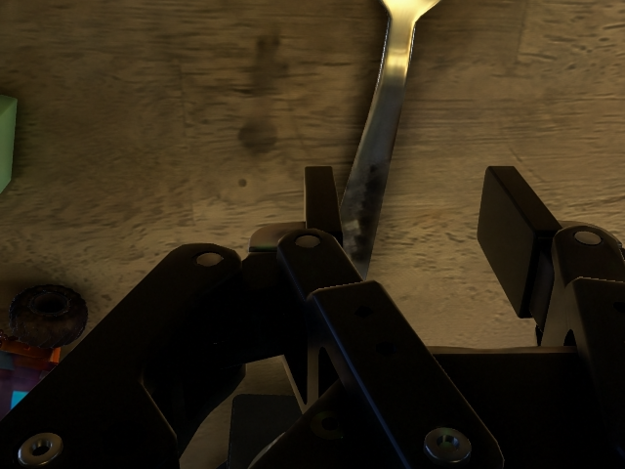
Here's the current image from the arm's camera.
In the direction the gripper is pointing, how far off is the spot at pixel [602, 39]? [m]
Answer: 0.064 metres
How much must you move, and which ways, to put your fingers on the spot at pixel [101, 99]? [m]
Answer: 0.093 metres left; 0.008 metres up; 0.066 metres forward
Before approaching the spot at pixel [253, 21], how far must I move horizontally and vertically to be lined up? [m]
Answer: 0.040 metres left; 0.033 metres up
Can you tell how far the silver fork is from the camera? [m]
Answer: 0.232 metres
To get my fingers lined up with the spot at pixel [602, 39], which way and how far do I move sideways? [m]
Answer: 0.074 metres right
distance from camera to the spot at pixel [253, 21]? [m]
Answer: 0.213 metres
